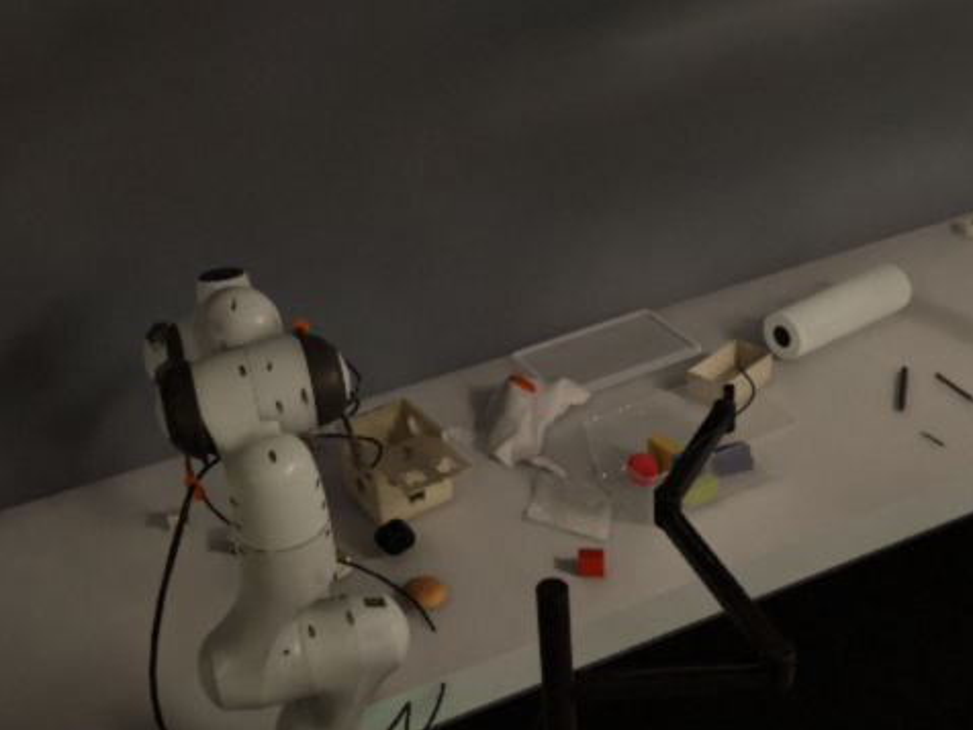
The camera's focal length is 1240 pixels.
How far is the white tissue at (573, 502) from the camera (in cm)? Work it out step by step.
Physical size: about 14.1 cm
Opposite edges: (535, 490), (610, 515)
Apparent size = sqrt((610 - 535)^2 + (515 - 490)^2) = 79 px
Depth = focal length * physical size / apparent size = 1240 * 14.1 / 79 = 221.3 cm
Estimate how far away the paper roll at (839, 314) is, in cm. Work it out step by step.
Physical size: about 9.6 cm
Opposite edges: (827, 288), (848, 333)
Apparent size = sqrt((848 - 827)^2 + (333 - 288)^2) = 50 px
Depth = focal length * physical size / apparent size = 1240 * 9.6 / 50 = 238.1 cm
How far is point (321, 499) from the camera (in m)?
1.38
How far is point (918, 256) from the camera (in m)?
2.74
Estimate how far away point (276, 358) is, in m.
1.38
